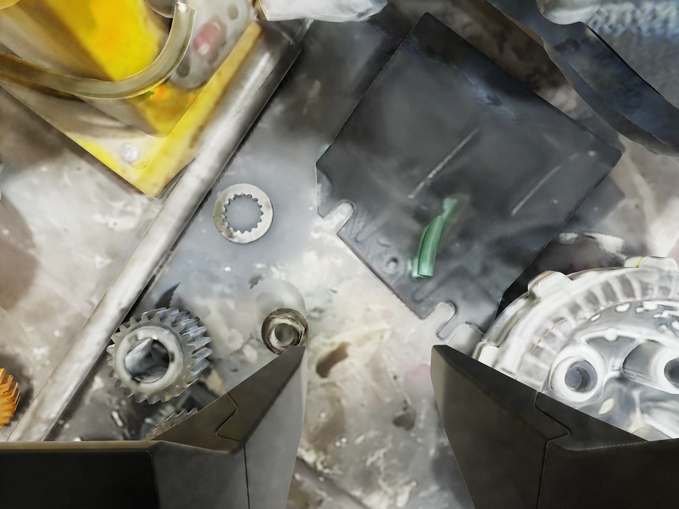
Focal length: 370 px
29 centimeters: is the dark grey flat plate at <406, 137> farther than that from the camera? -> no
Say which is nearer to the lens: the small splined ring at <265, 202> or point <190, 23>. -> point <190, 23>
